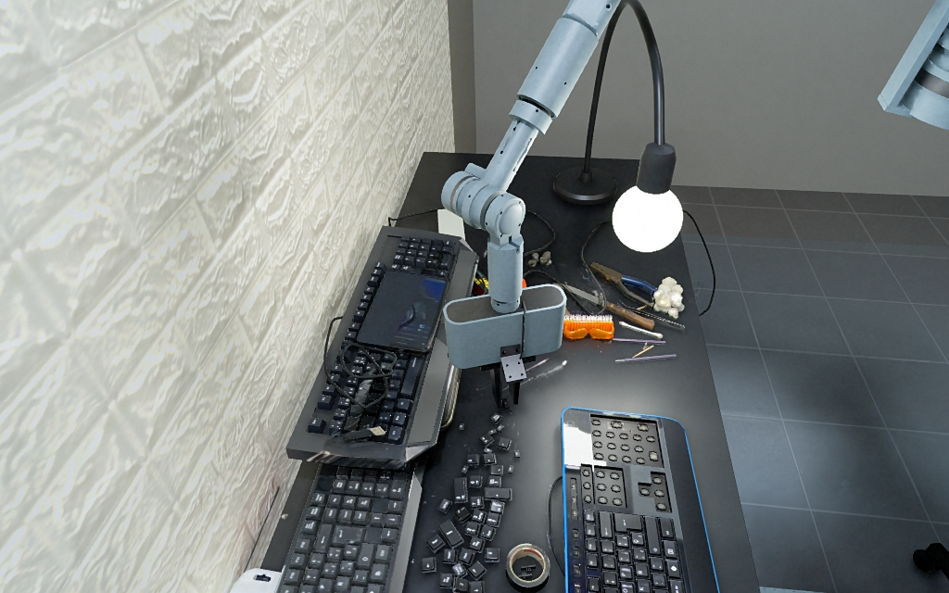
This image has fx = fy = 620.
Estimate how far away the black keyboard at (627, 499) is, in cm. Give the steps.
Real size ≈ 17.9 cm
Opposite edges: (562, 501), (699, 498)
Apparent size = sqrt((699 - 562)^2 + (501 - 498)^2) = 137 px
Depth = focal length * real size / apparent size = 620 * 17.9 / 137 = 81.0 cm
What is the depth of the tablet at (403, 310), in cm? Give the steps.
Real size ≈ 11.1 cm
Opposite edges: (372, 301), (439, 322)
Apparent size = sqrt((439 - 372)^2 + (322 - 301)^2) = 70 px
Depth = focal length * real size / apparent size = 620 * 11.1 / 70 = 98.3 cm
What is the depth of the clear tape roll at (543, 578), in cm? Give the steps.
Real size ≈ 5.0 cm
Opposite edges: (506, 568), (549, 568)
Apparent size = 549 - 506 = 43 px
Depth = focal length * real size / apparent size = 620 * 5.0 / 43 = 72.1 cm
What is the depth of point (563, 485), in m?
0.786
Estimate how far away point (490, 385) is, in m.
0.949
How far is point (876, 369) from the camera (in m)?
2.006
